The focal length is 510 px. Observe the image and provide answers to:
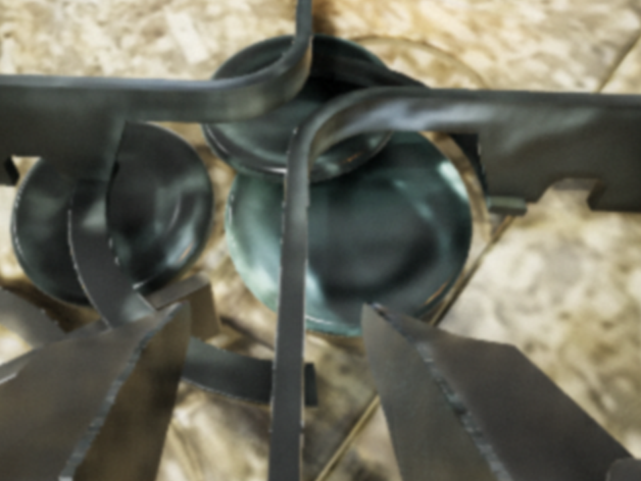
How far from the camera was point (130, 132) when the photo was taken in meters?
0.192

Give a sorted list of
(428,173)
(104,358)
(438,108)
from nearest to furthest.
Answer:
(104,358) < (438,108) < (428,173)

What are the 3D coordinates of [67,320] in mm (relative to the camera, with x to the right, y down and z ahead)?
(-91, 29, 175)

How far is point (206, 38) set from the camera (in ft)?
0.735

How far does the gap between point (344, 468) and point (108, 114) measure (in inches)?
4.55

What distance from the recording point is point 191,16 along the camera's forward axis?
0.229m

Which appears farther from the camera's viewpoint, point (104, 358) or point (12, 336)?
point (12, 336)

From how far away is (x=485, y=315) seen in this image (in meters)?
0.157

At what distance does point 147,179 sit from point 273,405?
0.129 meters

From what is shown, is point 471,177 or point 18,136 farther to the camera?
point 471,177

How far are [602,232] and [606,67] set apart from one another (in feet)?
0.298

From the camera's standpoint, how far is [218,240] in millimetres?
188

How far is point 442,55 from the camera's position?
22.1 centimetres

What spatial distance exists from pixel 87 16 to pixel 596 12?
0.229m

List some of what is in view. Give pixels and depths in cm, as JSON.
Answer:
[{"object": "black stove grate", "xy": [20, 108], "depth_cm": 13.2}]

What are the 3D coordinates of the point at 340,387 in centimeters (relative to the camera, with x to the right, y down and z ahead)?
(0.6, 4.8, 17.0)

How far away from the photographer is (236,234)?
18.1 centimetres

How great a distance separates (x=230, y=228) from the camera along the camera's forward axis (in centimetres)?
18.2
